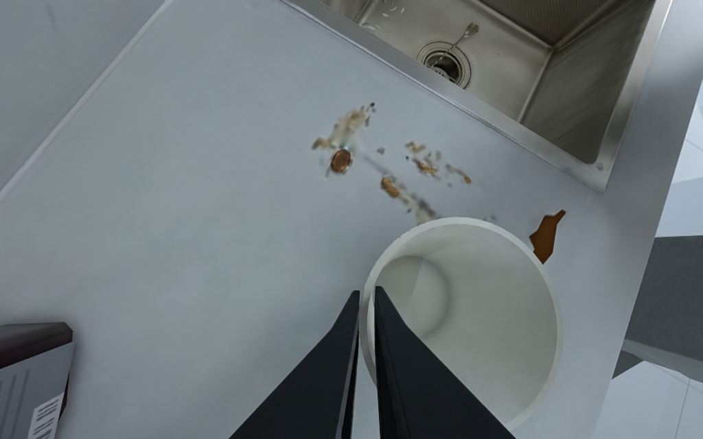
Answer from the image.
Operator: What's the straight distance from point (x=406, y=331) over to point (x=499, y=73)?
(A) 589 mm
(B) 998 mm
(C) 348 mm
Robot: (A) 589 mm
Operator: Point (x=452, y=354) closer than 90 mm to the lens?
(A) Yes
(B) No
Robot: (B) No
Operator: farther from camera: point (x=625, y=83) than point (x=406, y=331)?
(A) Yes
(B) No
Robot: (A) Yes
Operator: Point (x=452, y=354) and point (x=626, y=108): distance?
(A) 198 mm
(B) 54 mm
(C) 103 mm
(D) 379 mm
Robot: (D) 379 mm
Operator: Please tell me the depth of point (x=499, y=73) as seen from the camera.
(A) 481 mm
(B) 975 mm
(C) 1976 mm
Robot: (A) 481 mm
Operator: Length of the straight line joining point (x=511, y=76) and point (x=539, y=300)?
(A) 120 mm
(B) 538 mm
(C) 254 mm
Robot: (B) 538 mm
